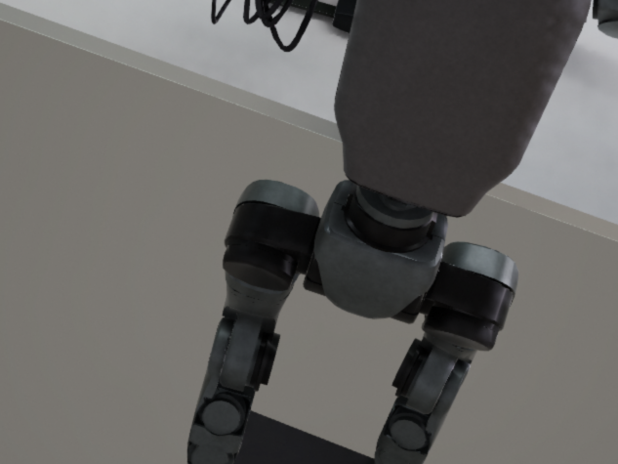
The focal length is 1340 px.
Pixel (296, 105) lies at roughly one hundred forty-nine centimetres from the camera.
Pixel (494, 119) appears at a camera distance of one hundred twenty-five centimetres.
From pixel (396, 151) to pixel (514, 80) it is fourteen centimetres.
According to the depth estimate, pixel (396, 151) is one hundred twenty-nine centimetres from the camera.
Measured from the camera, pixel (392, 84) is one hundred twenty-five centimetres away.
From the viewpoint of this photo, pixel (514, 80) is one hundred twenty-two centimetres away.
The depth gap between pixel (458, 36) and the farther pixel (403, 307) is twenty-one centimetres.
